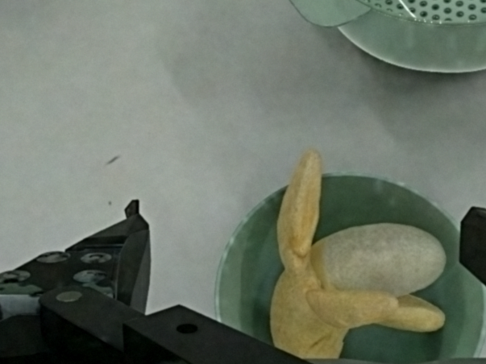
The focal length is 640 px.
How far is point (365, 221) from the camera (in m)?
0.377
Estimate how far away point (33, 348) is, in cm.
10.3
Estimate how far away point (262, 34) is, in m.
0.468
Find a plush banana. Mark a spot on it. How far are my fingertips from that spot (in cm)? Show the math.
Where the fingertips would meet: at (298, 220), depth ≈ 19.7 cm
Plush banana: at (338, 283), depth ≈ 31.6 cm
Ahead = object depth − fingertip depth = 31.6 − 19.7 = 11.9 cm
Right of the fingertips ≈ 4.2 cm
Down from the fingertips ≈ 3.1 cm
Straight-line distance = √(ahead² + right² + down²) = √(11.9² + 4.2² + 3.1²) = 13.0 cm
